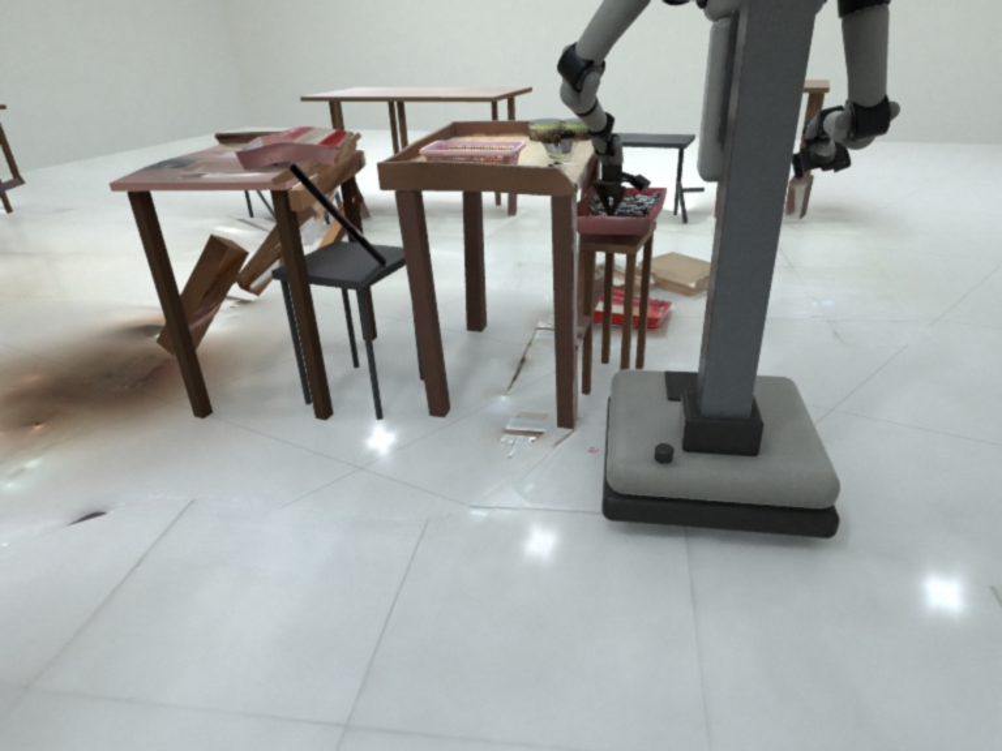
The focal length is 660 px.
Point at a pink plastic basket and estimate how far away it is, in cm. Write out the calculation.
Pixel: (440, 154)
Endpoints: (419, 152), (520, 152)
Apparent size = 520 − 419 = 101 px
Actual size ≈ 24.2 cm
Depth = focal length × actual size / apparent size = 660 × 24.2 / 101 = 158.1 cm
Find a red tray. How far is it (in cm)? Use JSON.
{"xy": [590, 224], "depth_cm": 172.8}
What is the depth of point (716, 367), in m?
1.33
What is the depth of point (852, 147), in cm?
139.4
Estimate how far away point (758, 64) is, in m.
1.07
